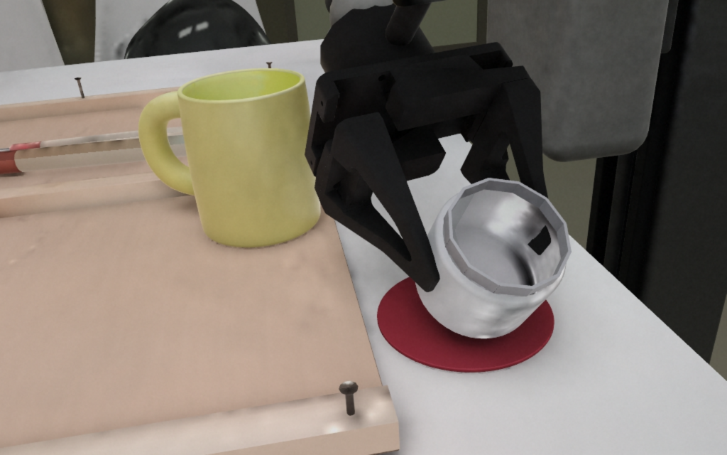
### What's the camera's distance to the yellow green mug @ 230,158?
About 14.2 inches

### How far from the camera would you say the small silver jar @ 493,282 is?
About 9.8 inches

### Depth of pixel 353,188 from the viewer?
About 11.8 inches

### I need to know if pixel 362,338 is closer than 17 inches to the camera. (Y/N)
Y

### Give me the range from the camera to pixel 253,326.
About 12.4 inches

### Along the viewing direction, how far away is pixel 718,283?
About 25.1 inches

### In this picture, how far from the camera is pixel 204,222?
About 15.6 inches

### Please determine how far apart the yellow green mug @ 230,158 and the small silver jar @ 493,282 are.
About 7.1 inches

